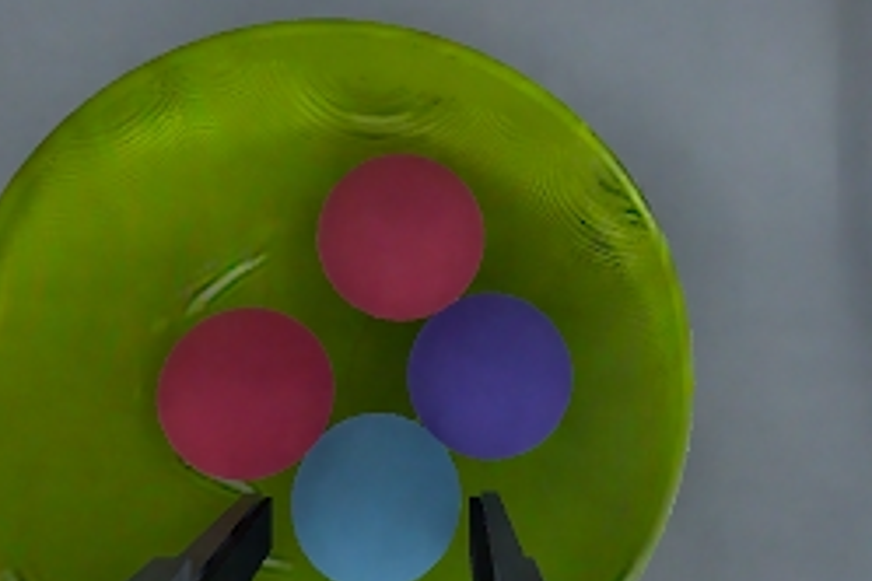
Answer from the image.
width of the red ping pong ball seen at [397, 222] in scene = 3.7 cm
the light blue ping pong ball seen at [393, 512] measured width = 3.6 cm
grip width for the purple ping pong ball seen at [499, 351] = 3.7 cm
